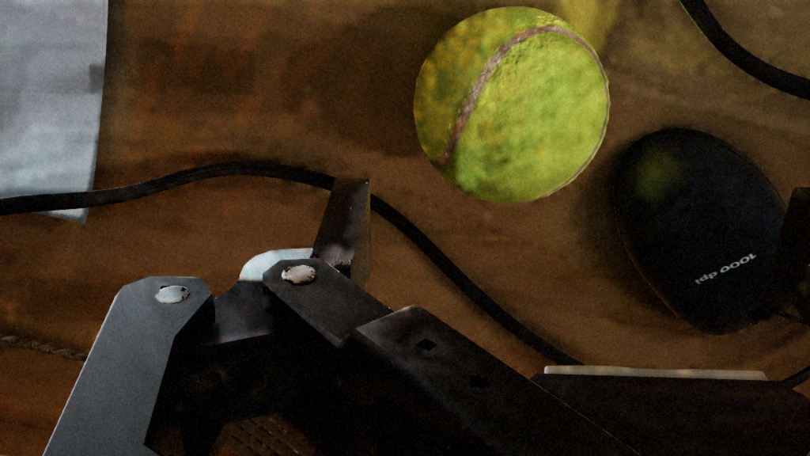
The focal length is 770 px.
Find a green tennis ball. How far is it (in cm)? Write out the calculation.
Location: (516, 72)
Edge pixels: (426, 154), (597, 54)
Size in the image = sqrt((597 - 426)^2 + (154 - 54)^2) = 198 px
Real size ≈ 6.0 cm
Depth = focal length * real size / size in the image = 770 * 6.0 / 198 = 23.3 cm
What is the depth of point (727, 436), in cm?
8.9
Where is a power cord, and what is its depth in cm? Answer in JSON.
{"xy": [77, 202], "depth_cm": 28.8}
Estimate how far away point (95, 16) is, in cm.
26.2
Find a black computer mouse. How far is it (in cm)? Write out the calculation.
Location: (713, 195)
Edge pixels: (634, 266), (776, 190)
Size in the image = sqrt((776 - 634)^2 + (266 - 190)^2) = 161 px
Real size ≈ 5.9 cm
Depth = focal length * real size / size in the image = 770 * 5.9 / 161 = 28.2 cm
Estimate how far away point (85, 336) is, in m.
0.378
